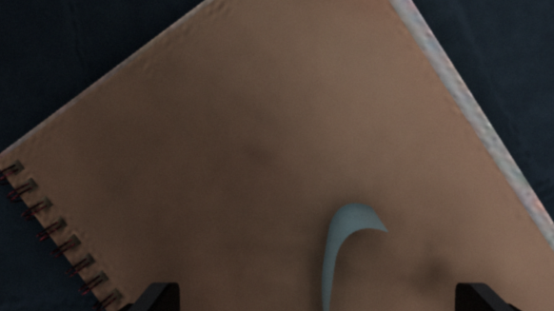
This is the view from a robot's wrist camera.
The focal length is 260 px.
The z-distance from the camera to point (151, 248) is ten centimetres.
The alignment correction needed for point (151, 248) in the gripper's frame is six centimetres to the left and one centimetre up.
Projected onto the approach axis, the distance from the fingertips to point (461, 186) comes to one centimetre.
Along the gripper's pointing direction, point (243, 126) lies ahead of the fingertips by one centimetre.
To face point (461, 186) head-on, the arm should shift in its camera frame up.
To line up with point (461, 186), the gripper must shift right.
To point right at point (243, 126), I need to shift three centimetres to the left and six centimetres up.
